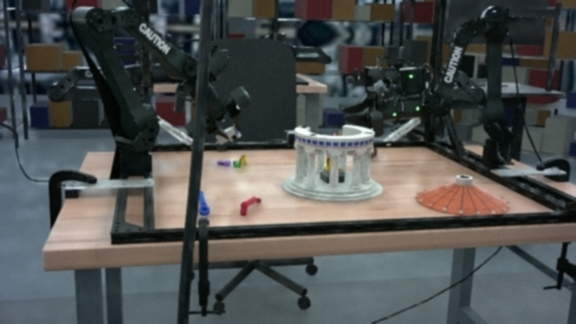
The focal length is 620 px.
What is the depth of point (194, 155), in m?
0.369
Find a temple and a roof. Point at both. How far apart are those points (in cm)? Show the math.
Temple: pixel (310, 188), depth ≈ 139.0 cm
Roof: pixel (465, 203), depth ≈ 131.4 cm
Gap in the image plane ≈ 32.8 cm
Depth gap = 139.0 − 131.4 = 7.6 cm
Total distance = √(gap in the image plane² + depth gap²) = √(32.8² + 7.6²) = 33.7 cm
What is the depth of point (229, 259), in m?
1.116
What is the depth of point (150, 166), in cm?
142.4
